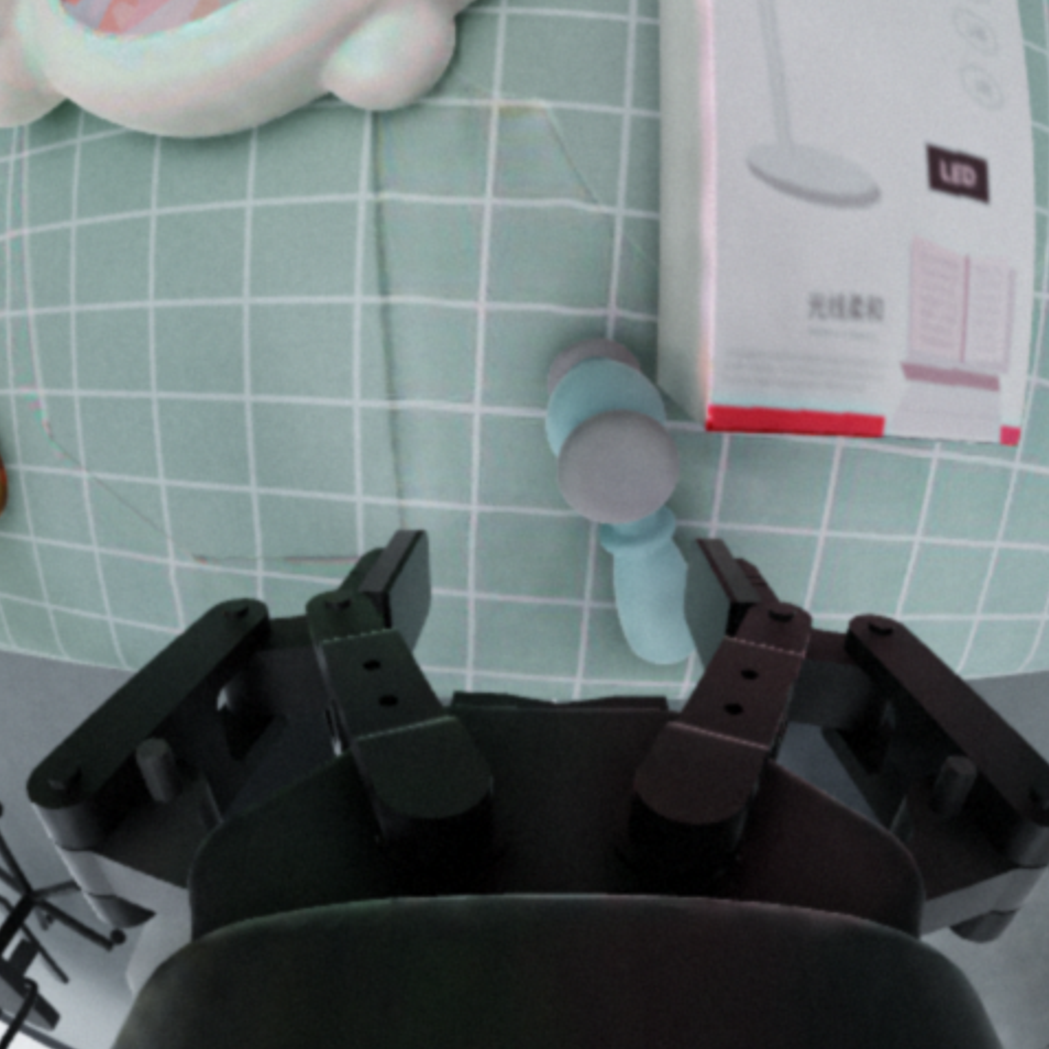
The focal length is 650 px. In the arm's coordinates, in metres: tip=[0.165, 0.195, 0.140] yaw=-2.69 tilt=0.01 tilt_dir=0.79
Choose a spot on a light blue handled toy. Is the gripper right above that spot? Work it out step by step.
Light blue handled toy: at (603, 462)
Going straight down, the gripper lands at: (561, 468)
Gap right in the picture ~ 0.011 m
Gap up in the picture ~ 0.022 m
Picture right, in the arm's axes = (cos(yaw), sin(yaw)) = (cos(-2.69), sin(-2.69)) = (-0.900, -0.436)
Picture up, in the arm's axes = (-sin(yaw), cos(yaw)) = (0.436, -0.900)
Move = gap right * picture right + gap up * picture up = 0.011 * (-0.900, -0.436) + 0.022 * (0.436, -0.900) = (0.000, -0.025) m
New position = tip + move = (0.165, 0.195) + (0.000, -0.025) = (0.165, 0.170) m
Length of the move = sqrt(0.000**2 + (-0.025)**2) = 0.025 m
Lined up (within 0.02 m)? 0.025 >= 0.02, so no
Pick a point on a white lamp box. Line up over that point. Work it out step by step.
White lamp box: at (849, 12)
Going straight down, the gripper lands at: (561, 468)
Gap right in the picture ~ 0.070 m
Gap up in the picture ~ 0.149 m
Picture right, in the arm's axes = (cos(yaw), sin(yaw)) = (cos(-2.69), sin(-2.69)) = (-0.900, -0.436)
Picture up, in the arm's axes = (-sin(yaw), cos(yaw)) = (0.436, -0.900)
Move = gap right * picture right + gap up * picture up = 0.070 * (-0.900, -0.436) + 0.149 * (0.436, -0.900) = (0.002, -0.165) m
New position = tip + move = (0.165, 0.195) + (0.002, -0.165) = (0.167, 0.030) m
Length of the move = sqrt(0.002**2 + (-0.165)**2) = 0.165 m
Lined up to begin with (within 0.02 m)? 0.165 >= 0.02, so no
